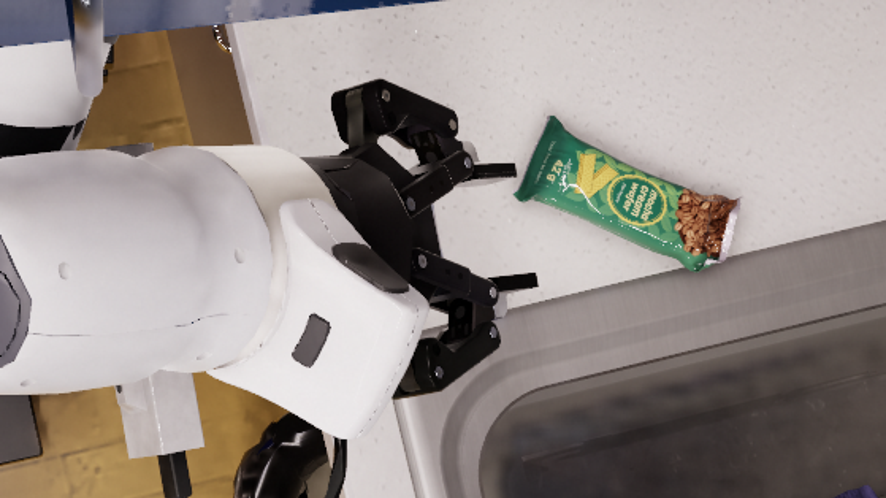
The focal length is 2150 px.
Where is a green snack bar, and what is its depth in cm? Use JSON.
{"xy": [701, 235], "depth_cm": 126.7}
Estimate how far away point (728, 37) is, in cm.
130.5
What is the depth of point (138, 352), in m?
0.77
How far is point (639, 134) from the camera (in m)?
1.29
